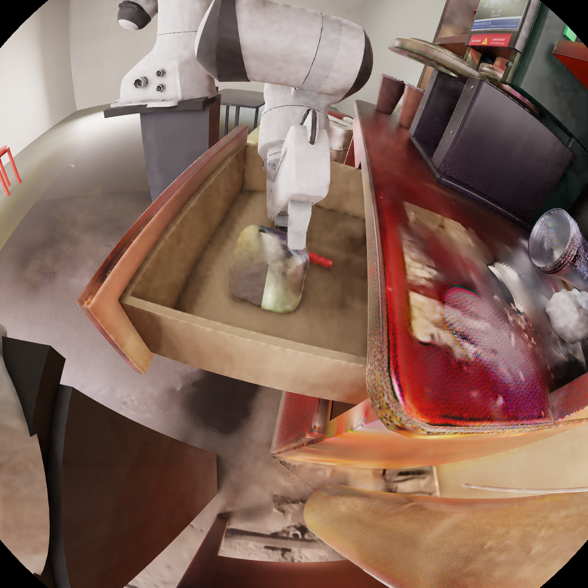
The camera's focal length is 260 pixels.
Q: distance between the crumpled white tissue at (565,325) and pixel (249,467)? about 89.0 cm
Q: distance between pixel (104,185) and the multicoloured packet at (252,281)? about 189.8 cm
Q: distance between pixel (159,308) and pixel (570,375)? about 40.8 cm
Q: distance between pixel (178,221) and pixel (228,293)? about 11.3 cm
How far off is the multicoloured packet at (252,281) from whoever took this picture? about 32.2 cm
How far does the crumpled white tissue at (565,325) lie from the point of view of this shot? about 17.3 cm
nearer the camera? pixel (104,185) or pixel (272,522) pixel (272,522)
